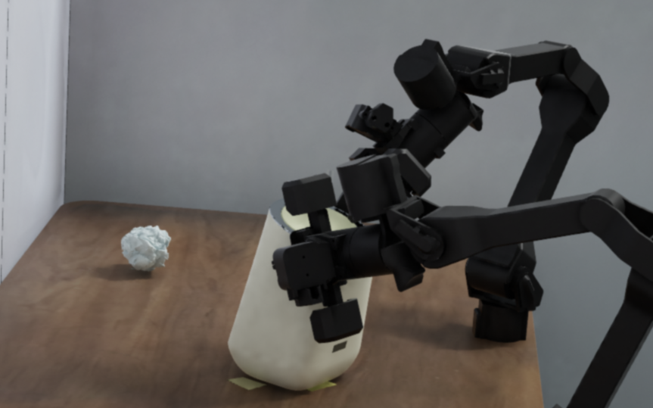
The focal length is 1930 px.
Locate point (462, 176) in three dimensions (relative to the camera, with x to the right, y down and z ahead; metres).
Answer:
(0.214, -0.043, 3.034)

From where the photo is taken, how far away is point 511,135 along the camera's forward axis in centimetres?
301.0

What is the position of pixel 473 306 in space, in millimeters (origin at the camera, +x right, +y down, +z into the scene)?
(204, 143, 2679)

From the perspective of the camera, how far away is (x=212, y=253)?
9.330 ft

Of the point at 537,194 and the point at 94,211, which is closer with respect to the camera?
the point at 537,194

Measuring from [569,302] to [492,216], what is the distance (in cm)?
107.3

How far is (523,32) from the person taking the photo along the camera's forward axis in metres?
2.964

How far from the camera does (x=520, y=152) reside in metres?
3.017

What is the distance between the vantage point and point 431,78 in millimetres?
2277

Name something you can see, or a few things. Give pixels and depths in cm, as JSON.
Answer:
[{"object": "crumpled paper", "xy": [135, 244], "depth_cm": 268.7}]

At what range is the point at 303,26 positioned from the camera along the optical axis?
2985 mm

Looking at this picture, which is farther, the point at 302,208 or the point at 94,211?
the point at 94,211

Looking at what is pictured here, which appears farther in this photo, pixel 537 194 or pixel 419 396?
pixel 537 194

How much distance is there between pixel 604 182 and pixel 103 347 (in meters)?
0.956

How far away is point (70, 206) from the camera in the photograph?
303.8 centimetres

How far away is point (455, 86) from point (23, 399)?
62.9 cm

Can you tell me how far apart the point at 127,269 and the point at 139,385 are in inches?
18.02

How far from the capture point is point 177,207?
3.079m
